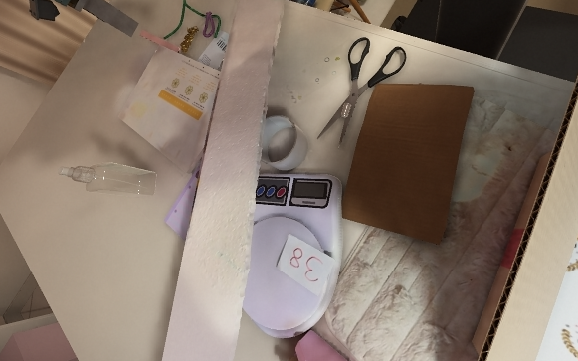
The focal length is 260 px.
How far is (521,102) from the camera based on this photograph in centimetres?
31.1

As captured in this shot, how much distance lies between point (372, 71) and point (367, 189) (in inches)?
7.70

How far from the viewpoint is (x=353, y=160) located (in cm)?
38.9

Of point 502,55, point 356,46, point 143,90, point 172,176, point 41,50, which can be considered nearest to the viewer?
point 356,46

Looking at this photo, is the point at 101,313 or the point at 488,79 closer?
the point at 488,79

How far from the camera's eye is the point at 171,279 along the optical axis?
49.8 cm

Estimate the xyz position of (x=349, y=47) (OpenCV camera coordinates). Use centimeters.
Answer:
(10.7, -23.2, 42.8)

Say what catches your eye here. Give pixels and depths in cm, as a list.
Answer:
- cardboard box [513,358]: 13.8 cm
- flat rectangular board [419,154]: 34.6 cm
- long pale strip [206,270]: 31.8 cm
- lilac kitchen scale [289,203]: 39.7 cm
- beige quilted mat [420,307]: 32.4 cm

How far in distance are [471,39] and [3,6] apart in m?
1.64

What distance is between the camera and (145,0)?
701mm

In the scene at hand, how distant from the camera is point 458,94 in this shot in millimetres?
335

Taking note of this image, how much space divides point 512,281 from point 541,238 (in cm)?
3.2

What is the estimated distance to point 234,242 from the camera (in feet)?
1.05

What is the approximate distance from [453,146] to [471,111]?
0.186 ft

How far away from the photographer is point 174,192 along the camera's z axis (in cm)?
53.3

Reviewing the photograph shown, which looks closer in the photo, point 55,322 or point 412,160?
point 412,160

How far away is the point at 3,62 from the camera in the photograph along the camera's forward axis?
115.6cm

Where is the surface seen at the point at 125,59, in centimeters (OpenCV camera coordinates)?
(-41.1, -31.4, 68.4)
